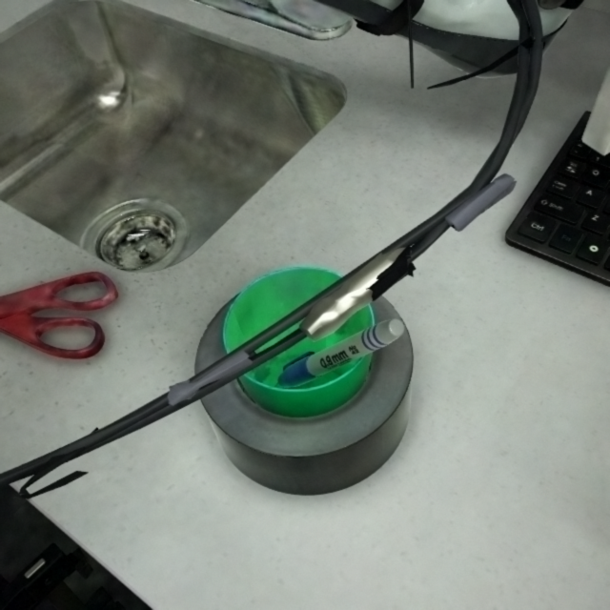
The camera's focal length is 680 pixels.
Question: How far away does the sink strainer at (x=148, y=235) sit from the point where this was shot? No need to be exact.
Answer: roughly 0.76 metres

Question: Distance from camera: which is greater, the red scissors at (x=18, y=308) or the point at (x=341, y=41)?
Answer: the point at (x=341, y=41)

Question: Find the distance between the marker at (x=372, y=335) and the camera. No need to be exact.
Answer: roughly 0.30 metres

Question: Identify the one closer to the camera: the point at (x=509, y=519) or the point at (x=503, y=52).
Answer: the point at (x=509, y=519)

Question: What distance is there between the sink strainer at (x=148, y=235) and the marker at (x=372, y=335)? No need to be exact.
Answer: roughly 0.51 metres

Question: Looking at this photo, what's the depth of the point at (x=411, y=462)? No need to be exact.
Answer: roughly 0.38 metres

